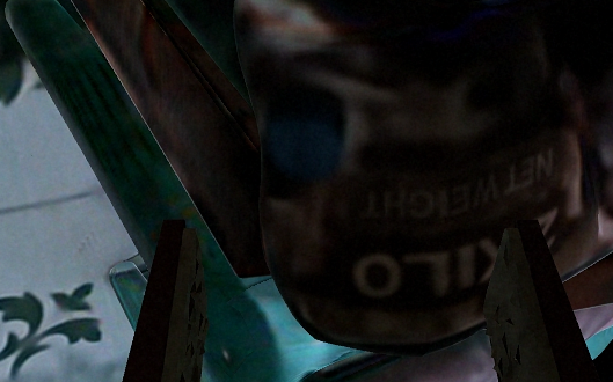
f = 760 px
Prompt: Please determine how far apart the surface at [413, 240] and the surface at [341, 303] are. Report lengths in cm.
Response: Best guess: 2 centimetres.

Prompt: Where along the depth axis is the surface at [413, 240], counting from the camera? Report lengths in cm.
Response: Depth: 16 centimetres.

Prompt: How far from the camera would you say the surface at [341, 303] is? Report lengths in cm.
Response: The camera is 17 centimetres from the surface at [341, 303].

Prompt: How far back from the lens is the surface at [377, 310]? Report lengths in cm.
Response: About 17 centimetres from the camera.

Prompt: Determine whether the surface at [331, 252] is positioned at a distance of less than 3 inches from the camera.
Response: No.

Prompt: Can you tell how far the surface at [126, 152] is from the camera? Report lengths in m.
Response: Approximately 0.51 metres.

